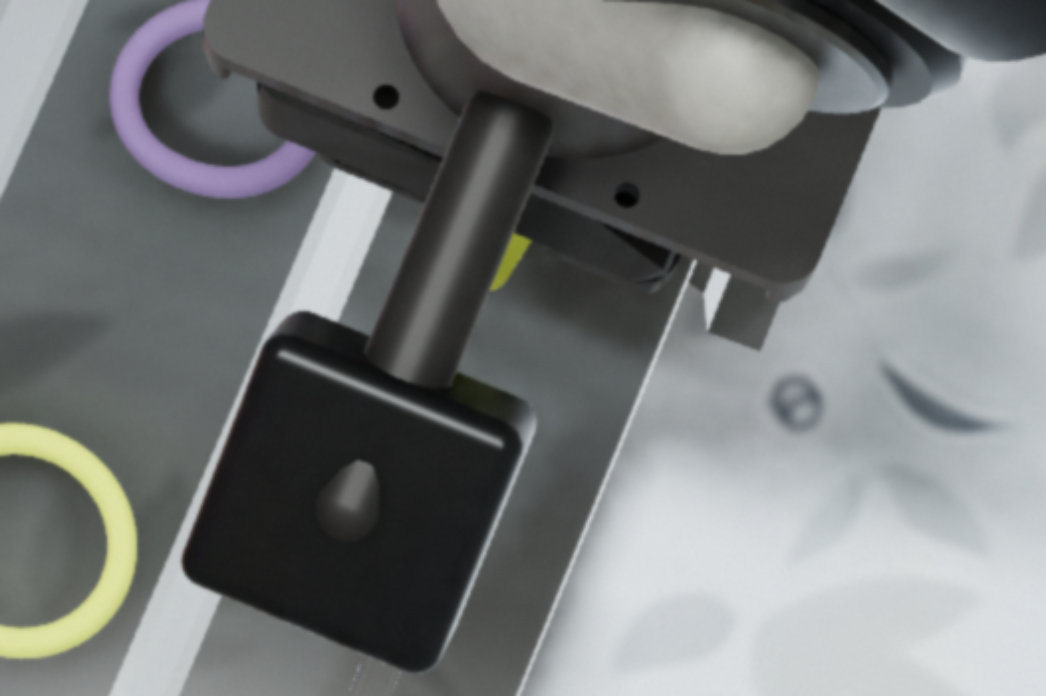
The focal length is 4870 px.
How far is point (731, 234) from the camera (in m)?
0.745
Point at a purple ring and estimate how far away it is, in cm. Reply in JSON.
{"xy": [157, 26], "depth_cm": 88.7}
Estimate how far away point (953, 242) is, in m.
0.883
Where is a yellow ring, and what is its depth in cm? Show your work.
Pixel: (112, 512)
Endpoints: (18, 424), (18, 657)
Apparent span = 657 - 424 = 233 px
Actual span ≈ 4.2 cm
Distance from the camera = focal length × actual span / apparent span = 4870 × 4.2 / 233 = 87.8 cm
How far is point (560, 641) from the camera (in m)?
0.868
